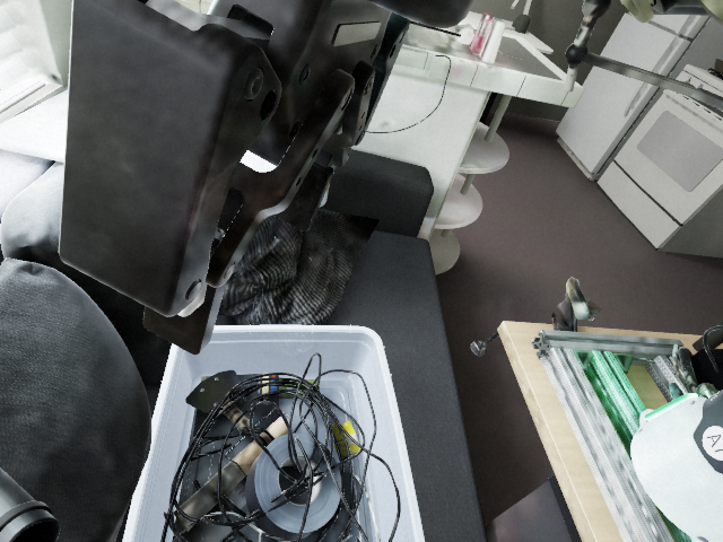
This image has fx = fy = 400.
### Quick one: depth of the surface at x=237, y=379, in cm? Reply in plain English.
Depth: 80.1 centimetres.

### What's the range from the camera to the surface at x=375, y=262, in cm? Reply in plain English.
I'd say 121.8 centimetres.

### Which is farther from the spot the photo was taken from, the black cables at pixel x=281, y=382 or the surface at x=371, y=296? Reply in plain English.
The surface at x=371, y=296.

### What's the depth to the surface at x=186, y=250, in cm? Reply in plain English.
Depth: 7.8 centimetres.

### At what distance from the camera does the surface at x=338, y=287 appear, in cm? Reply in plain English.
102.3 centimetres or so.

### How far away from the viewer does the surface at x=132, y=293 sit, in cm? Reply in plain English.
Around 8.4 centimetres.

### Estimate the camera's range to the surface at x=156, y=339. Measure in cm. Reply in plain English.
The depth is 75.8 centimetres.

